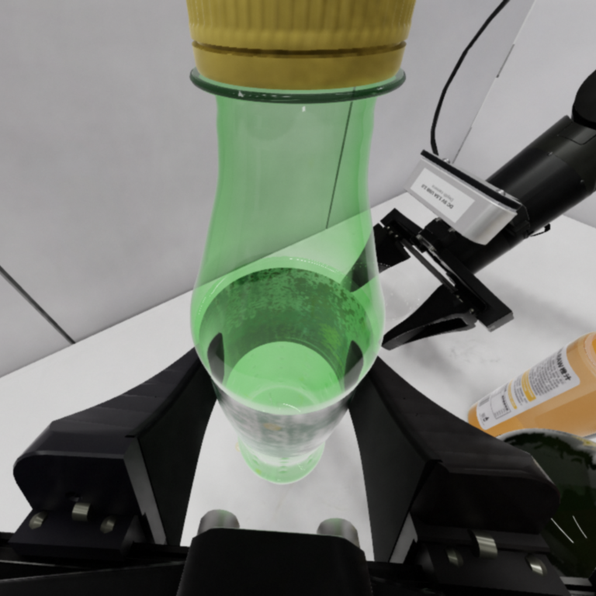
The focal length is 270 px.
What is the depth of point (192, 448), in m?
0.089
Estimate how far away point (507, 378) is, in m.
0.298
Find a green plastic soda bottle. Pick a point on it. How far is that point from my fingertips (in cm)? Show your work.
Where the fingertips would meet: pixel (284, 354), depth ≈ 12.3 cm
Green plastic soda bottle: pixel (292, 196), depth ≈ 4.4 cm
Forward = object depth − fingertip depth = 4.4 − 12.3 = -7.9 cm
Right of the fingertips ≈ -0.1 cm
Down from the fingertips ≈ -4.1 cm
Distance = √(forward² + right² + down²) = √((-7.9)² + (-0.1)² + (-4.1)²) = 8.9 cm
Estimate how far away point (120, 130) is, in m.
0.221
